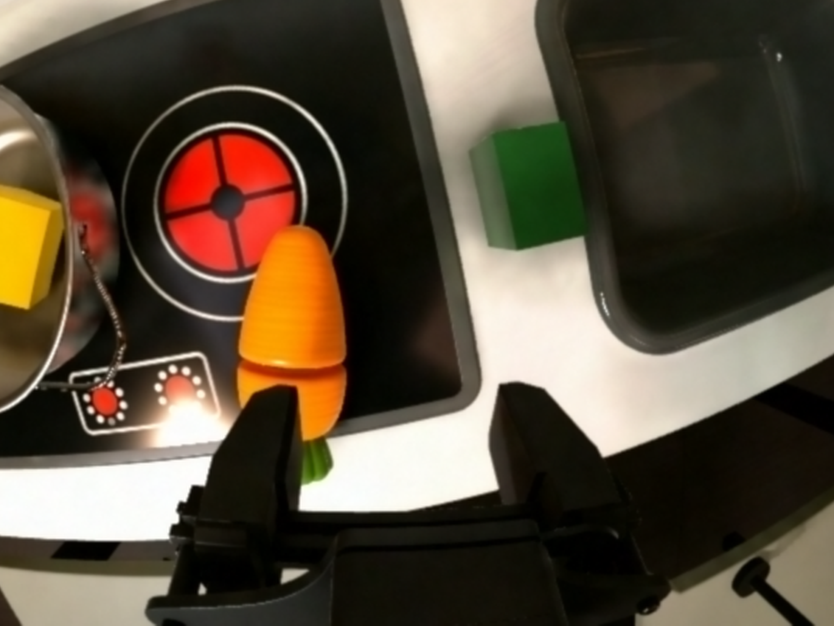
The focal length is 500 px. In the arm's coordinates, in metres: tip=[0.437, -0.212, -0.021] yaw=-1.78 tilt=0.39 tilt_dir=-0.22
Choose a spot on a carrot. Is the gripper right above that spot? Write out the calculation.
Carrot: pixel (289, 316)
Going straight down, the gripper lands at: (387, 356)
Gap right in the picture ≈ -0.032 m
Gap up in the picture ≈ 0.022 m
Picture right, in the arm's axes = (cos(yaw), sin(yaw)) = (cos(-1.78), sin(-1.78)) = (-0.208, -0.978)
Picture up, in the arm's axes = (-sin(yaw), cos(yaw)) = (0.978, -0.208)
Move = gap right × picture right + gap up × picture up = -0.032 × (-0.208, -0.978) + 0.022 × (0.978, -0.208) = (0.028, 0.027) m
Goal = tip + move = (0.437, -0.212) + (0.028, 0.027) = (0.465, -0.185) m
Length of the move = √(0.028² + 0.027²) = 0.039 m
Lined up (within 0.02 m)? 0.039 ≥ 0.02, so no
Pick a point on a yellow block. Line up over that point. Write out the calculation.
Yellow block: pixel (0, 258)
Going straight down, the gripper lands at: (387, 356)
Gap right in the picture ≈ -0.140 m
Gap up in the picture ≈ 0.040 m
Picture right, in the arm's axes = (cos(yaw), sin(yaw)) = (cos(-1.78), sin(-1.78)) = (-0.208, -0.978)
Picture up, in the arm's axes = (-sin(yaw), cos(yaw)) = (0.978, -0.208)
Move = gap right × picture right + gap up × picture up = -0.140 × (-0.208, -0.978) + 0.040 × (0.978, -0.208) = (0.068, 0.129) m
Goal = tip + move = (0.437, -0.212) + (0.068, 0.129) = (0.505, -0.083) m
Length of the move = √(0.068² + 0.129²) = 0.146 m
Lined up before moving (within 0.02 m)? 0.146 ≥ 0.02, so no
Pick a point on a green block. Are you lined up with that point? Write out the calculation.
Green block: pixel (547, 210)
Going straight down, the gripper lands at: (387, 356)
Gap right in the picture ≈ 0.050 m
Gap up in the picture ≈ 0.055 m
Picture right, in the arm's axes = (cos(yaw), sin(yaw)) = (cos(-1.78), sin(-1.78)) = (-0.208, -0.978)
Picture up, in the arm's axes = (-sin(yaw), cos(yaw)) = (0.978, -0.208)
Move = gap right × picture right + gap up × picture up = 0.050 × (-0.208, -0.978) + 0.055 × (0.978, -0.208) = (0.043, -0.060) m
Goal = tip + move = (0.437, -0.212) + (0.043, -0.060) = (0.480, -0.272) m
Length of the move = √(0.043² + (-0.060)²) = 0.074 m
Lined up (within 0.02 m)? 0.074 ≥ 0.02, so no
